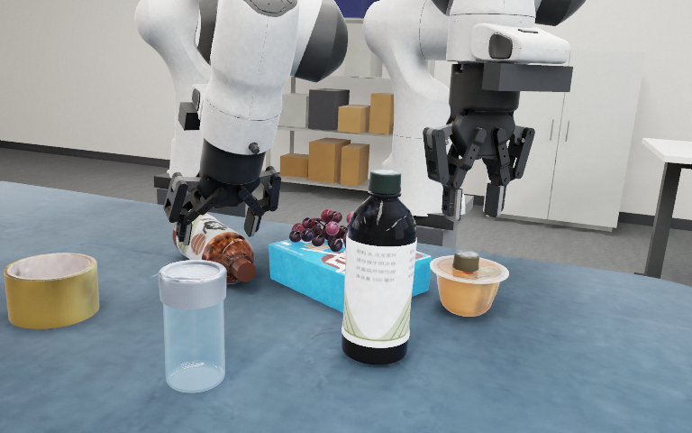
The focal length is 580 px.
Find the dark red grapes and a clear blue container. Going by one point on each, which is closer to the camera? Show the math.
Dark red grapes: at (307, 230), depth ≈ 74.7 cm
Clear blue container: at (197, 338), depth ≈ 48.8 cm
Depths: 48.8 < 74.7
Closer: clear blue container
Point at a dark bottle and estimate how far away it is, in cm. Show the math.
Pixel: (371, 285)
Edges: (374, 365), (384, 194)
Size in pixels = √((384 - 374)² + (365 - 194)²) = 171 px
Physical size ≈ 16.5 cm
Depth = focal length · physical size / size in pixels = 580 · 16.5 / 171 = 56.0 cm
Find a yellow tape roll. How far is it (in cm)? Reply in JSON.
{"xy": [63, 299], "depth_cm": 60.6}
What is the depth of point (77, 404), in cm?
47.9
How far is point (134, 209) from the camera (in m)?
1.088
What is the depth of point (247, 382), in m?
0.524
